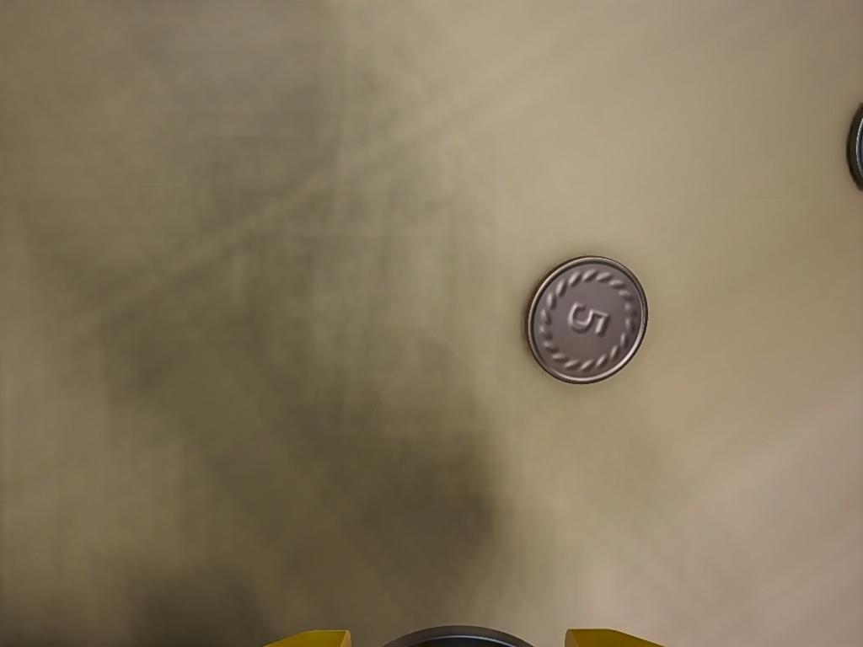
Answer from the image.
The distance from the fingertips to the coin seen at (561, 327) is 7.1 centimetres.
